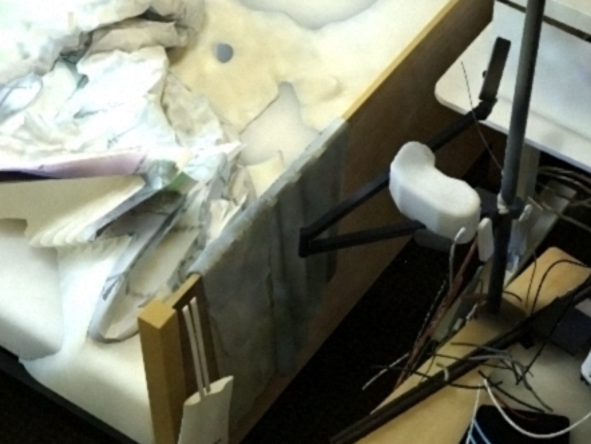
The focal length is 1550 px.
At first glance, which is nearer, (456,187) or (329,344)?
(456,187)

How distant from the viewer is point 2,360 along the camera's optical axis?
3.665 meters

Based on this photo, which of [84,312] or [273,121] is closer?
[84,312]

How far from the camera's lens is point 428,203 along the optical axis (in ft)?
9.983

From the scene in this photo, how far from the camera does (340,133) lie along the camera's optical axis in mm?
3380

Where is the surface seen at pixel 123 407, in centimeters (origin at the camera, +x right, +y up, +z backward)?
(-38.0, -41.0, -343.1)

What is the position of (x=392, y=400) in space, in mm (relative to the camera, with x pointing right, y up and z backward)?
(199, -366, -3175)

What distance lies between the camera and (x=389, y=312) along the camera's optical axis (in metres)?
4.295

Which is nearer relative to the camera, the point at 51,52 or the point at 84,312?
the point at 84,312

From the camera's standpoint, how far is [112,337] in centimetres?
340.8

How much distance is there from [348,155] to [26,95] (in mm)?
851

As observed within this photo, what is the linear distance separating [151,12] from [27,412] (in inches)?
43.25

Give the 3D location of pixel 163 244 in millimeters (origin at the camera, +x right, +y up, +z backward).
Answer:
(-294, -49, -3458)

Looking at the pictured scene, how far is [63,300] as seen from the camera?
3547mm

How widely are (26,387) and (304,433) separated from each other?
0.786 m

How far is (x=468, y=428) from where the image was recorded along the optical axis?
313.6cm

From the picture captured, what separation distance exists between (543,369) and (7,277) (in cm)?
125.2

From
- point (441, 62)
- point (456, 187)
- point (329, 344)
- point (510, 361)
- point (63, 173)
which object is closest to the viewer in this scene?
point (456, 187)

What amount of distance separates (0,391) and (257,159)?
3.168 feet

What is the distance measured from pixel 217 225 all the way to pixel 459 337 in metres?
0.623

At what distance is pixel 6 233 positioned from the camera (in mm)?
3687

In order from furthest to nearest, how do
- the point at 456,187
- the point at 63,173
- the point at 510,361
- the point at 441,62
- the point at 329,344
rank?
1. the point at 329,344
2. the point at 441,62
3. the point at 63,173
4. the point at 510,361
5. the point at 456,187

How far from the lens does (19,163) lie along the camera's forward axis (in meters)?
3.683
